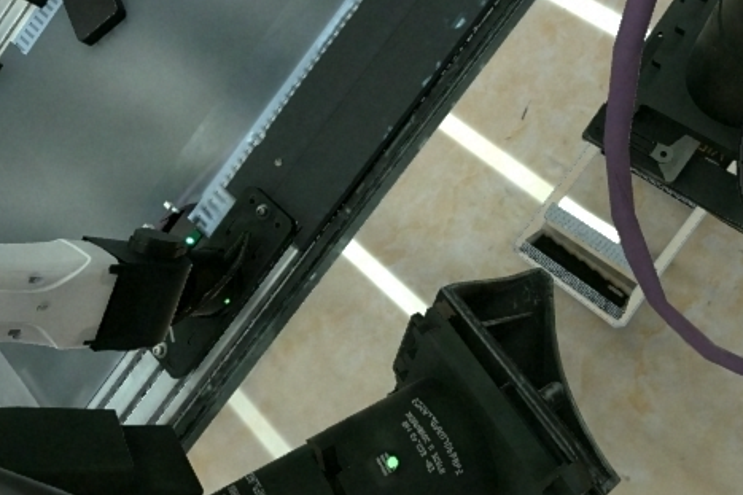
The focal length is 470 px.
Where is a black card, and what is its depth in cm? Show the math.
Location: (584, 269)
Edge pixels: (533, 234), (628, 301)
Size in the image = √((628 - 533)² + (301 - 234)²) = 116 px
True size ≈ 8.5 cm
Depth = focal length × true size / size in the image = 470 × 8.5 / 116 = 34.4 cm
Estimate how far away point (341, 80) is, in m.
0.479
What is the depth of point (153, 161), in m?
0.534
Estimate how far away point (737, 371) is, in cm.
17.3
